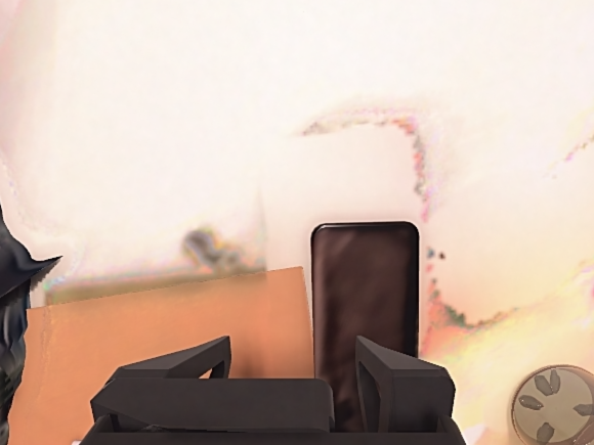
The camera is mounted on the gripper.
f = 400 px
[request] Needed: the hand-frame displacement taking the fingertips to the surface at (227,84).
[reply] 5.0 cm left, then 13.2 cm up, then 13.3 cm forward
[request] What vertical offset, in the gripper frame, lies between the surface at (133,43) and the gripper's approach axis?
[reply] 15.8 cm up
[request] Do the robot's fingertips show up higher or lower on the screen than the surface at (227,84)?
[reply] Lower
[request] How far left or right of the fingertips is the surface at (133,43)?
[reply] 11.5 cm left
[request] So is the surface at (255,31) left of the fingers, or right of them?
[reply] Left
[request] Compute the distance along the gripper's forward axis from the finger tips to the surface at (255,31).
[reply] 14.1 cm
